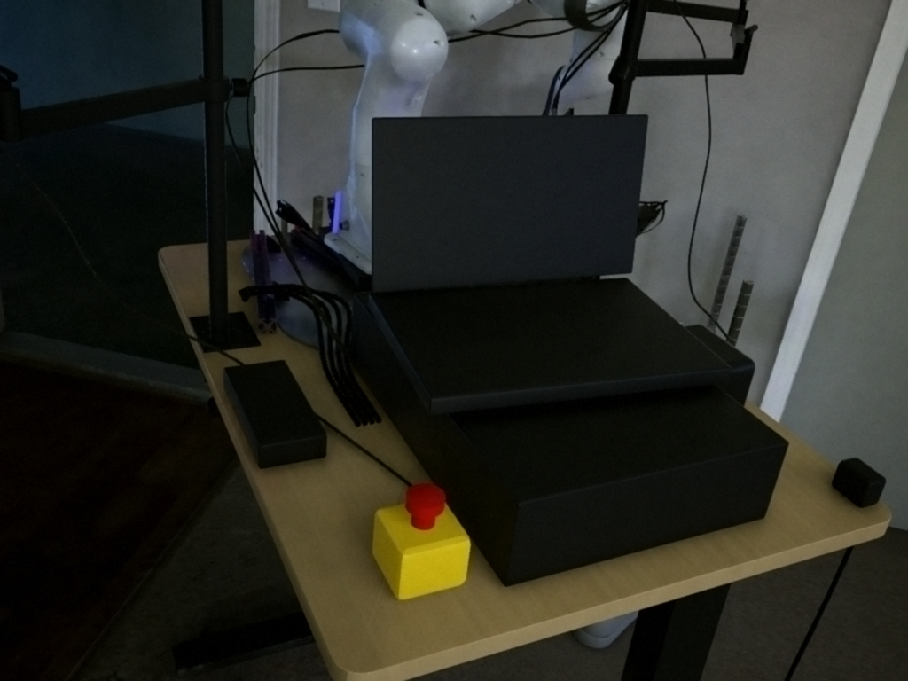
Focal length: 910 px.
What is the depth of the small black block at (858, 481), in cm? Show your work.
Actual size ≈ 4.6 cm
Opposite edges: (846, 498), (870, 466)
Apparent size = √((870 - 846)² + (498 - 466)²) = 40 px
Distance = focal length × actual size / apparent size = 910 × 4.6 / 40 = 104.7 cm
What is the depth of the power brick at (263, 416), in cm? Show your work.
Actual size ≈ 8.4 cm
Opposite edges: (240, 427), (306, 398)
Apparent size = √((306 - 240)² + (427 - 398)²) = 72 px
Distance = focal length × actual size / apparent size = 910 × 8.4 / 72 = 106.2 cm
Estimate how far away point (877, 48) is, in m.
1.917
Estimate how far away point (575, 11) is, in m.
1.412
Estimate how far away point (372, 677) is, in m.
0.784
